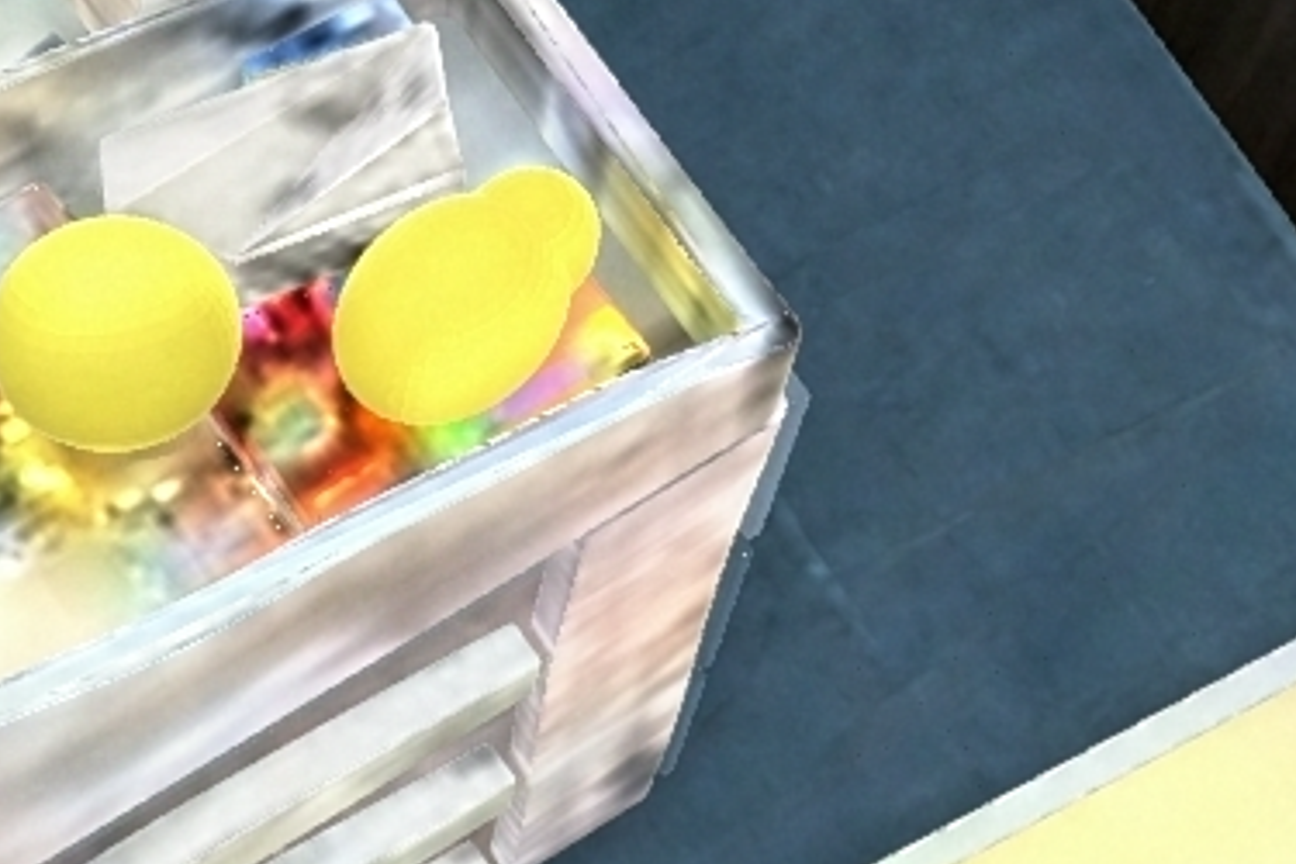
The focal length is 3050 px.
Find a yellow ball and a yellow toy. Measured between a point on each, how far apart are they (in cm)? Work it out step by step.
Yellow ball: pixel (88, 316), depth ≈ 39.2 cm
Yellow toy: pixel (502, 298), depth ≈ 40.3 cm
Gap in the image plane ≈ 5.2 cm
Depth gap = 40.3 - 39.2 = 1.1 cm
Straight-line distance = √(gap in the image plane² + depth gap²) = √(5.2² + 1.1²) = 5.3 cm
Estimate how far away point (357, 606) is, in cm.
40.9
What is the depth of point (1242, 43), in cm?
118.1
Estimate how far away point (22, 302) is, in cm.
39.4
